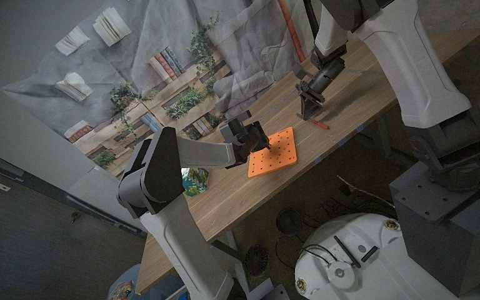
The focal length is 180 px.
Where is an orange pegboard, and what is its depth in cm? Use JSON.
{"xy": [285, 144], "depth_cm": 70.6}
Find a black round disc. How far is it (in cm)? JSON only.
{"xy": [254, 262], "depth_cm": 129.7}
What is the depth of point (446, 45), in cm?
57.0
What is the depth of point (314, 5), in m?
1.028
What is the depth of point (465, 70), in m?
0.649
